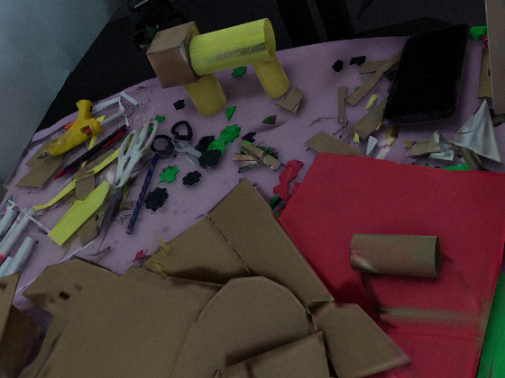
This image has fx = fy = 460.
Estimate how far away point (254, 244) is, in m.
0.493
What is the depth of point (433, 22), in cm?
139.5
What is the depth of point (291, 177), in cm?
55.1
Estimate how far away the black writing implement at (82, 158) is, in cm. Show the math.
Real span ~ 9.9 cm
Endpoints: (54, 179), (101, 145)
Apparent span = sqrt((101 - 54)**2 + (179 - 145)**2) = 58 px
Distance = focal length * real span / apparent span = 460 * 9.9 / 58 = 78.5 cm
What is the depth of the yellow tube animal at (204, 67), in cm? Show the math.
Real span ~ 18.2 cm
Endpoints: (154, 71), (279, 62)
Apparent span = sqrt((279 - 154)**2 + (71 - 62)**2) = 125 px
Distance = focal length * real span / apparent span = 460 * 18.2 / 125 = 67.0 cm
